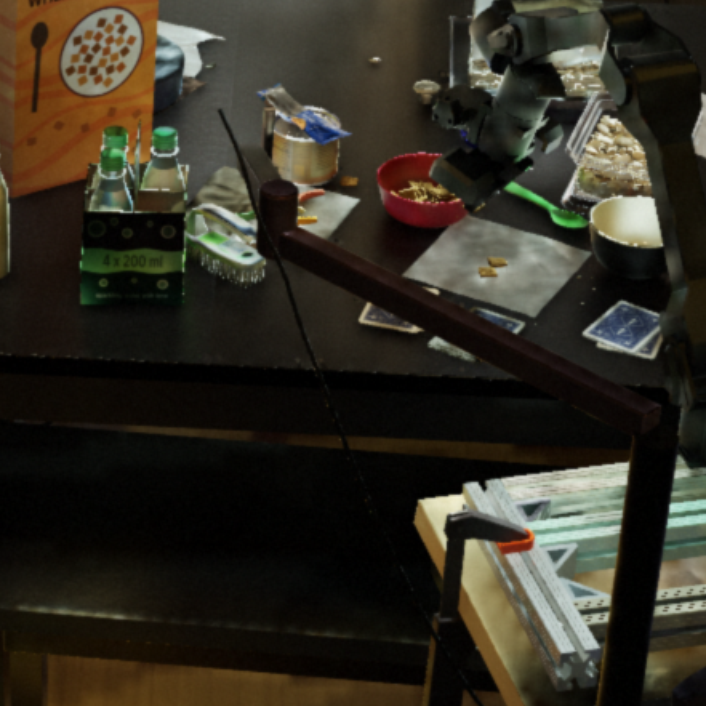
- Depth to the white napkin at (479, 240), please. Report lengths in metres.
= 2.98
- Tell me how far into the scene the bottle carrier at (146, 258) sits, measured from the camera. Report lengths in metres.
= 2.80
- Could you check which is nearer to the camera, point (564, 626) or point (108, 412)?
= point (564, 626)
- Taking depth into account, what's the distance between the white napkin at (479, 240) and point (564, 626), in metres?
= 0.71
